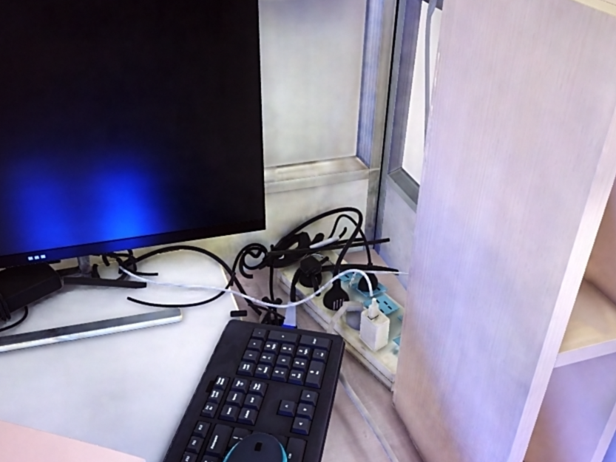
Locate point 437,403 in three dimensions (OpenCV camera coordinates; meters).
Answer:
(0.131, 0.174, 0.636)

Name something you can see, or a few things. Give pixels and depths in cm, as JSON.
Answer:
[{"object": "black power adapter", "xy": [4, 284], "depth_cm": 78.6}]

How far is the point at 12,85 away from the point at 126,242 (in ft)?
0.709

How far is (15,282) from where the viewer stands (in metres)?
0.790

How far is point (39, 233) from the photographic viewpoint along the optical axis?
72.9cm

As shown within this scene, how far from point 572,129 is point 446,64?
6.23 inches

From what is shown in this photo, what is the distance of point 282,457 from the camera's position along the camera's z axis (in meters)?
0.575

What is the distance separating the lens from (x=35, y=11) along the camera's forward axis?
2.015ft

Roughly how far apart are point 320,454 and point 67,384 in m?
0.294

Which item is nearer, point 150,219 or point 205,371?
point 205,371

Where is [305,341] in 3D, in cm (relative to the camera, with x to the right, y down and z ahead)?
(-0.3, 12.8, 73.6)

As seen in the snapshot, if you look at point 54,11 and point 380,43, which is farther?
point 380,43

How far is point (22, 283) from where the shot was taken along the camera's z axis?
0.789 m

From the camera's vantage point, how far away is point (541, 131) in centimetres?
41.5

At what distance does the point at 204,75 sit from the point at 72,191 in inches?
7.76

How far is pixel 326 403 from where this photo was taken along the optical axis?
0.666m

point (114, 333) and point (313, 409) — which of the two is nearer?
point (313, 409)

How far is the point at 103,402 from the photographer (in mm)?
680
